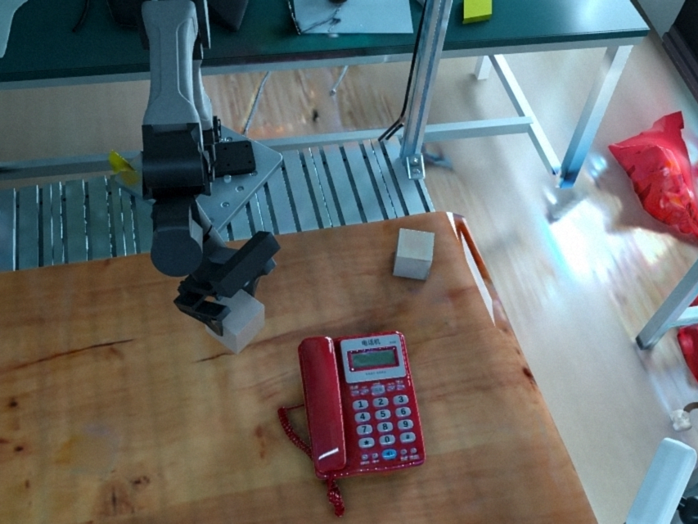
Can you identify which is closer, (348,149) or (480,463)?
(480,463)

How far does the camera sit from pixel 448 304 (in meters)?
1.259

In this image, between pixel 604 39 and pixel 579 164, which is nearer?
pixel 604 39

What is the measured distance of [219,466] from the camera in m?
1.077

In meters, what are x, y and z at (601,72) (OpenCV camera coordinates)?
(0.643, -0.482, 1.915)

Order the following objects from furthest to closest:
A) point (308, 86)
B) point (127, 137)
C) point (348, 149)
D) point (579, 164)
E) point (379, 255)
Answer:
point (308, 86) > point (127, 137) > point (579, 164) > point (348, 149) > point (379, 255)

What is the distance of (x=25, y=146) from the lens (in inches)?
93.78

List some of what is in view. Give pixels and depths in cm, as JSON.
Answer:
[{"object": "red coiled telephone cord", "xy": [282, 411], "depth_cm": 111.8}, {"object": "cube", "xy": [405, 262], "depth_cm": 124.9}]

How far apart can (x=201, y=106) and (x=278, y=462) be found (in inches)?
21.86

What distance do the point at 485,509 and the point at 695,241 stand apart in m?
1.605

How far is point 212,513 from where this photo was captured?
1038 mm

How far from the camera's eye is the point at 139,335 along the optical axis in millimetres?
1188

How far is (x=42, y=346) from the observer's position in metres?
1.165

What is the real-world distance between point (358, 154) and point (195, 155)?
0.624 meters

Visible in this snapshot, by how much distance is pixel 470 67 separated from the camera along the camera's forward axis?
107.71 inches

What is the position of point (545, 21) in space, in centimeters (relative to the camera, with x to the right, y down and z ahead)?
(44.9, -54.9, 171.9)

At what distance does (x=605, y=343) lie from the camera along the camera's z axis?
6.928 feet

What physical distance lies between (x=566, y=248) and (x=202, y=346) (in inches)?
56.56
